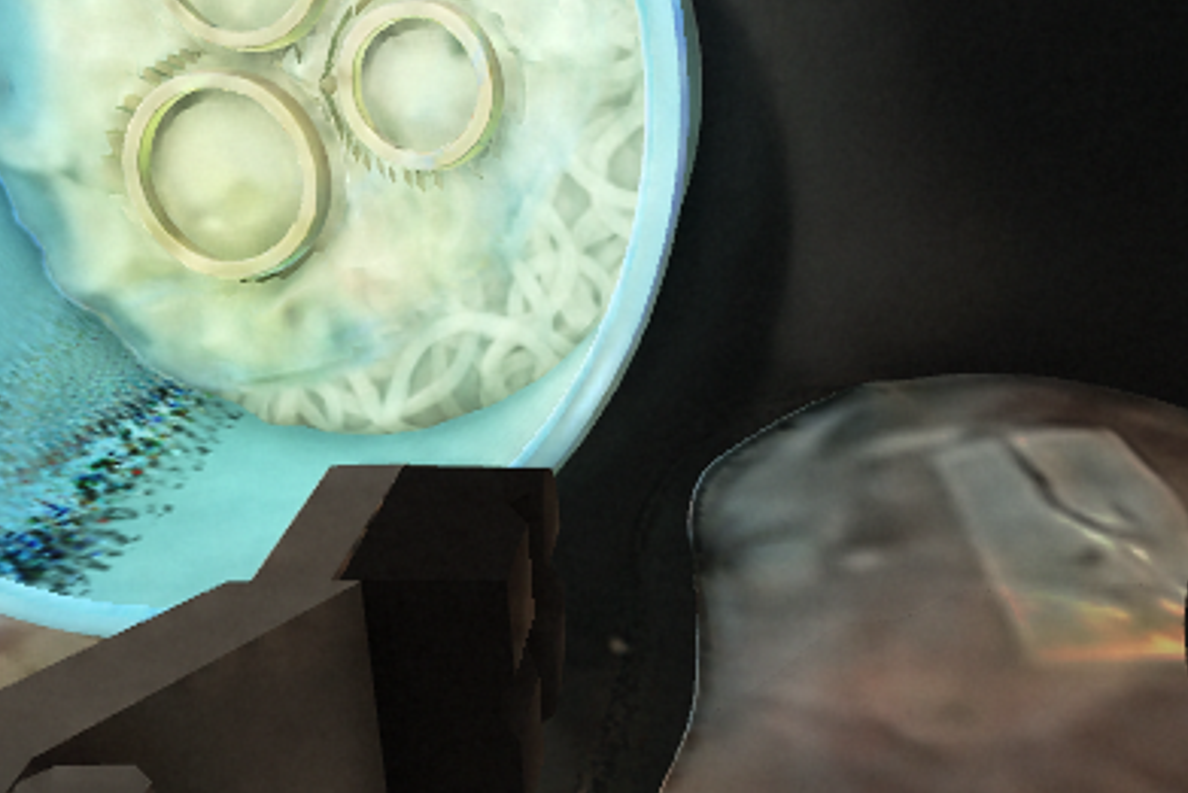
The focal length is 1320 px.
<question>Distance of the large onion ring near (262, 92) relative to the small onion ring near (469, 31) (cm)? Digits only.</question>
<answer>4.3</answer>
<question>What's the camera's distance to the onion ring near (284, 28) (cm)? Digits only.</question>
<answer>25.2</answer>
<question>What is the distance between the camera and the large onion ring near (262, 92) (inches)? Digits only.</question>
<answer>10.0</answer>
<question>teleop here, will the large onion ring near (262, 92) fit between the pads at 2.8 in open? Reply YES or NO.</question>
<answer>YES</answer>
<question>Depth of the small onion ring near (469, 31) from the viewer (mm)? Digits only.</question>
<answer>249</answer>
